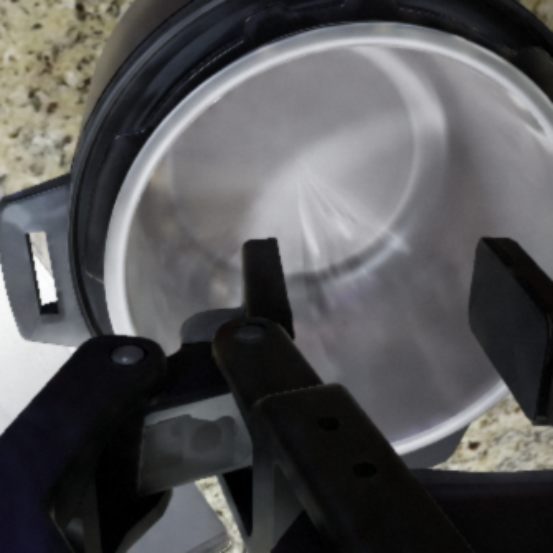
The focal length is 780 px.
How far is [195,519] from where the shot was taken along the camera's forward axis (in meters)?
0.722

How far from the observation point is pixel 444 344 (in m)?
0.396

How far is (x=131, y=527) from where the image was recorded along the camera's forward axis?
0.383 ft

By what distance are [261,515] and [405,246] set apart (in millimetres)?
365

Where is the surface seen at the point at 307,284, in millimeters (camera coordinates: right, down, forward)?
(18, 4, 467)

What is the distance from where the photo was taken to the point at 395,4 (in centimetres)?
28.2

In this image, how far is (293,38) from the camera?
26.9 centimetres

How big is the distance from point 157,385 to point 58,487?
2.5 cm

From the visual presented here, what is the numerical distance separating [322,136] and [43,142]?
0.600 feet

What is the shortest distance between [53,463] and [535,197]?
297mm

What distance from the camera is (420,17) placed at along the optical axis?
0.285 m

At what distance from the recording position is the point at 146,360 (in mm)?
115

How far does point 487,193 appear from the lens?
0.401 meters

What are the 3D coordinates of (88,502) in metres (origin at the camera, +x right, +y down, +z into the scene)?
(-0.024, 0.028, 0.100)

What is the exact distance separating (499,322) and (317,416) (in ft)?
0.232

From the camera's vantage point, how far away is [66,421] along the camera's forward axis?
10.1 cm

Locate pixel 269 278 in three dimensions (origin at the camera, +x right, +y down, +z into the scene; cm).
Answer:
(-0.1, 0.0, 14.3)
